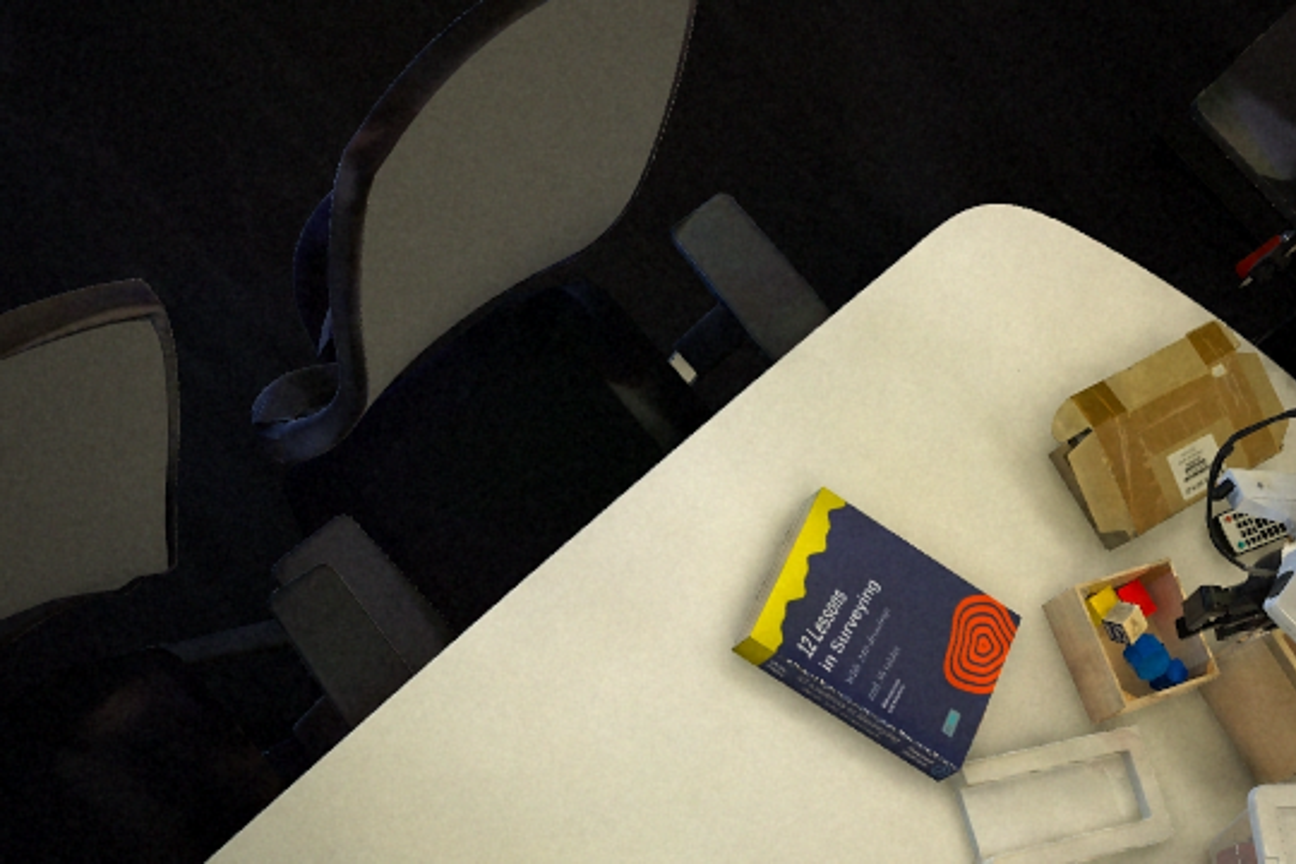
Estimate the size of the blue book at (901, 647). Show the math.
Real size ≈ 24.7 cm
Edge pixels: (773, 566), (988, 703)
Size in the image = √((988 − 773)² + (703 − 566)²) = 255 px
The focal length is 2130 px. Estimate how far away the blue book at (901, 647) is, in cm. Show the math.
Distance from the camera = focal length × real size / size in the image = 2130 × 24.7 / 255 = 206.3 cm
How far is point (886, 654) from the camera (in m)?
2.02
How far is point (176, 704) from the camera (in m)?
2.03
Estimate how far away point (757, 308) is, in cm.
235.0
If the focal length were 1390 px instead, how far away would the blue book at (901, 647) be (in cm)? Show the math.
Distance from the camera = focal length × real size / size in the image = 1390 × 24.7 / 255 = 134.6 cm
